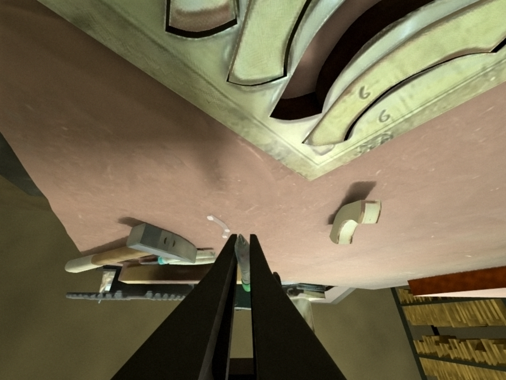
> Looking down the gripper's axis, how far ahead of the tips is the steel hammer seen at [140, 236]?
9.9 centimetres
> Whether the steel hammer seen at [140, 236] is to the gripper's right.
no
